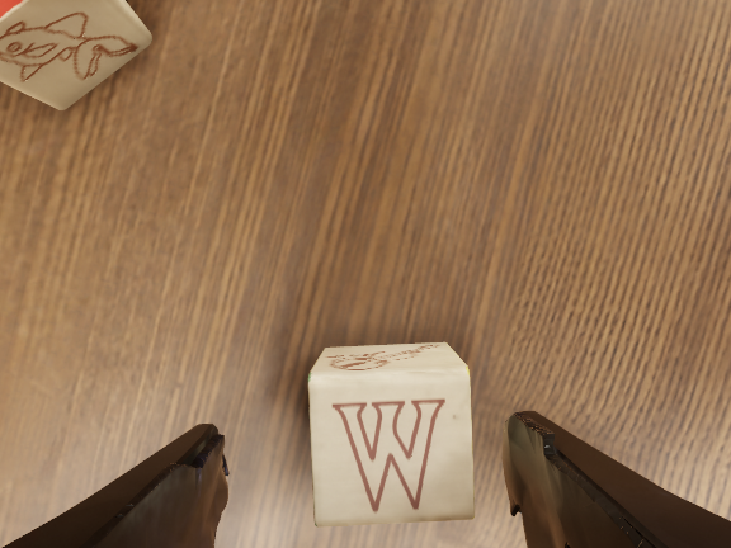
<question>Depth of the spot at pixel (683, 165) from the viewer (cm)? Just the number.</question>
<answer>11.3</answer>
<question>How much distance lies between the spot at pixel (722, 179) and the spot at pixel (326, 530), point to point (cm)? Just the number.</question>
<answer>13.2</answer>
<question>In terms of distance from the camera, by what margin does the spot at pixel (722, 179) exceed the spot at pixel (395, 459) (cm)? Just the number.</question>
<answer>2.7</answer>
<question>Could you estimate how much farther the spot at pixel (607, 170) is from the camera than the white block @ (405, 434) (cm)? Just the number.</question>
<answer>2.8</answer>
